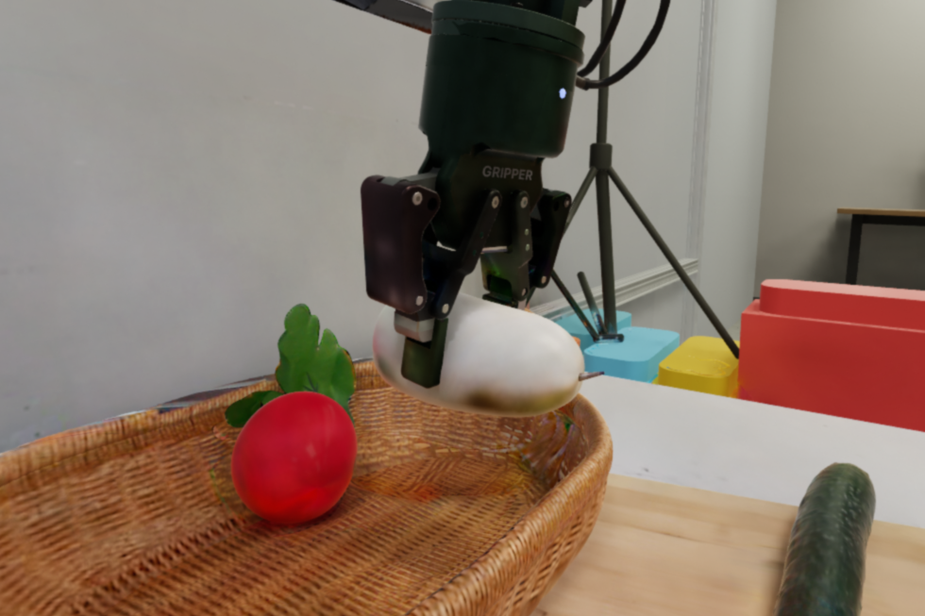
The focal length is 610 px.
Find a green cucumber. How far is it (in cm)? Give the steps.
Location: (825, 569)
Edges: (776, 594), (862, 597)
Size in the image = √((862 - 776)² + (597 - 594)²) = 86 px
Physical size ≈ 4.0 cm
Distance from the camera = focal length · physical size / size in the image = 610 · 4.0 / 86 = 28.4 cm
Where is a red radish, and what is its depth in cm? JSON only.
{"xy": [288, 458], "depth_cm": 34.8}
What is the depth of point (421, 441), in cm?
47.0
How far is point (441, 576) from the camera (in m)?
0.324
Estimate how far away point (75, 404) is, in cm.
57.5
